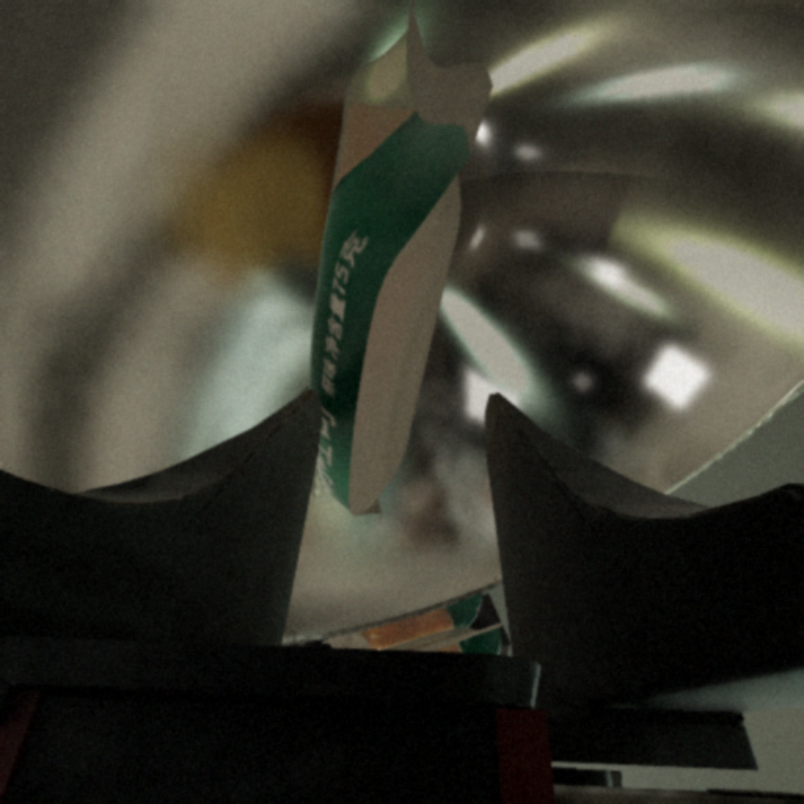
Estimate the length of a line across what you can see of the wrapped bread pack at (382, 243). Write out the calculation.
Real size ≈ 12.6 cm
Opposite edges: (325, 488), (427, 56)
Apparent size = √((427 − 325)² + (488 − 56)²) = 444 px
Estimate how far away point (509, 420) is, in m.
0.120
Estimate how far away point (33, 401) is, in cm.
15.3
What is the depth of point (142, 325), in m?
0.191
